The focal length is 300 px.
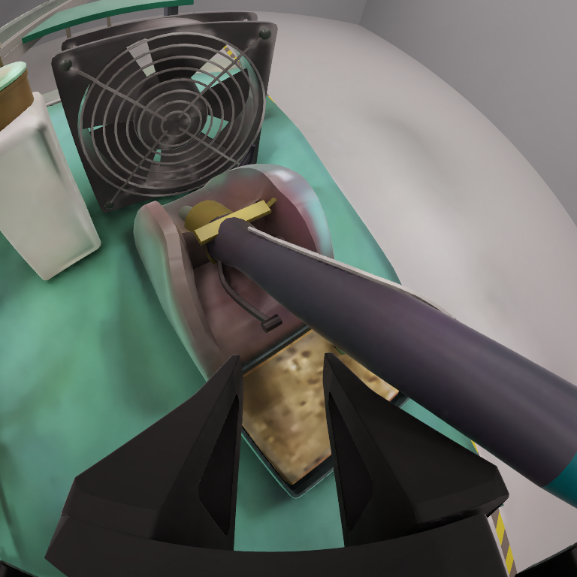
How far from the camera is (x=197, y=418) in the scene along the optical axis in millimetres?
62

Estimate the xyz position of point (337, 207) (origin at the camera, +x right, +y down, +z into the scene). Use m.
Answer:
(0.037, -0.061, 0.218)

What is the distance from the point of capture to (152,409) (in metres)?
0.14

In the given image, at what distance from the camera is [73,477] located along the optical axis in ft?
0.36

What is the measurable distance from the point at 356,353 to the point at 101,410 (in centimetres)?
14.5

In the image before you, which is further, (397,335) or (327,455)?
(327,455)

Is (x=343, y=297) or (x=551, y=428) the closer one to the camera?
(x=551, y=428)

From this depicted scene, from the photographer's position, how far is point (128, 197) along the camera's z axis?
18.9cm

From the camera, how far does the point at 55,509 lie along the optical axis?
0.10 m

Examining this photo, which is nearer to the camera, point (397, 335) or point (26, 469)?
point (397, 335)

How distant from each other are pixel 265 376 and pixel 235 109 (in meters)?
0.18

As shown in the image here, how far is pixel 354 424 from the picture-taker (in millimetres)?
65

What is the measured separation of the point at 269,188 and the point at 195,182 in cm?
11.4

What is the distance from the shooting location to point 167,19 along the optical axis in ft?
0.37

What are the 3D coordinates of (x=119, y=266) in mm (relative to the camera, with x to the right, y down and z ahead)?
(-110, -14, 173)

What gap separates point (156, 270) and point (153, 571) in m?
0.12

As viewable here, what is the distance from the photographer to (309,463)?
0.11 meters

